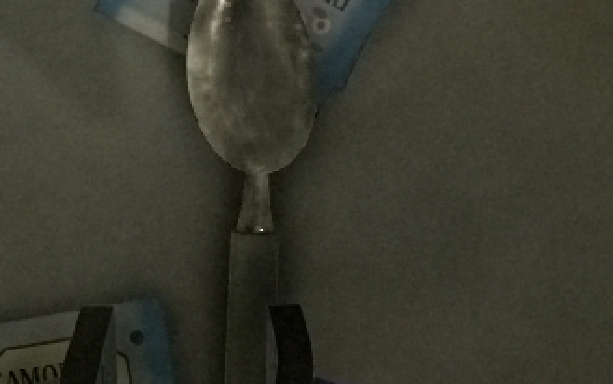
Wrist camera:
depth of the spoon at <271, 81>
Approx. 25.0 centimetres.
How far do you reckon the spoon at <271, 81> is from the point at <259, 125>?
Approx. 1.2 centimetres.
If you measured straight from the point at <99, 120> to the point at <338, 248> with a ruler, what would you get?
Approx. 7.2 centimetres.
how far between the point at <340, 289> and the point at <522, 327>
Approx. 5.1 centimetres.
Taking depth into account, what's the distance between the point at <403, 131> and the point at <498, 97>?
Approx. 2.6 centimetres.
